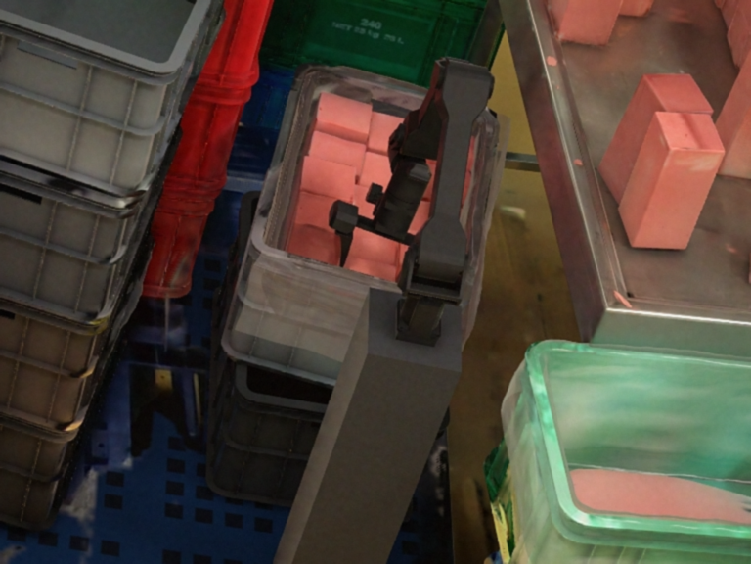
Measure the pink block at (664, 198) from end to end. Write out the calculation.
True size: about 22.1 cm
Edge pixels: (646, 247), (696, 113)
Apparent size = sqrt((696 - 646)^2 + (247 - 113)^2) = 143 px
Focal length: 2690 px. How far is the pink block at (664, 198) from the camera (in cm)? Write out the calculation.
Depth = focal length * true size / apparent size = 2690 * 22.1 / 143 = 415.7 cm
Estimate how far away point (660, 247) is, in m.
4.110
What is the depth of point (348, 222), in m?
4.161
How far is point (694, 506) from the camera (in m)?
4.087
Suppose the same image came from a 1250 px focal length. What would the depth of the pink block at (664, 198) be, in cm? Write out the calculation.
Depth = focal length * true size / apparent size = 1250 * 22.1 / 143 = 193.2 cm
